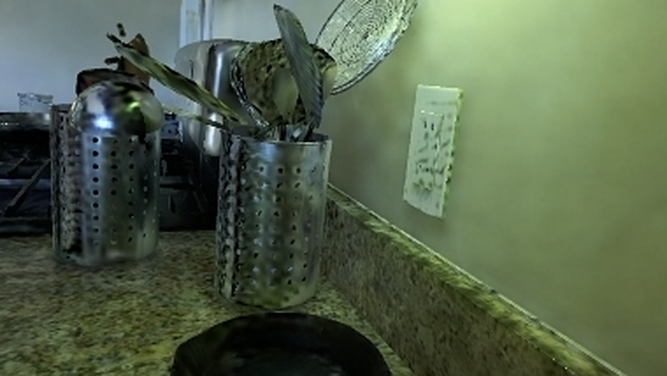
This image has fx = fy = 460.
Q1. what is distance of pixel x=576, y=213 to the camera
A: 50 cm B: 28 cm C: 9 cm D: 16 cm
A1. B: 28 cm

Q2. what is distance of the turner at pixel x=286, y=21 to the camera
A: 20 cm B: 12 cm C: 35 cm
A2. C: 35 cm

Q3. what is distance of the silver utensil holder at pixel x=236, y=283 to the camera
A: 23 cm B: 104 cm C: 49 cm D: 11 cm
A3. C: 49 cm

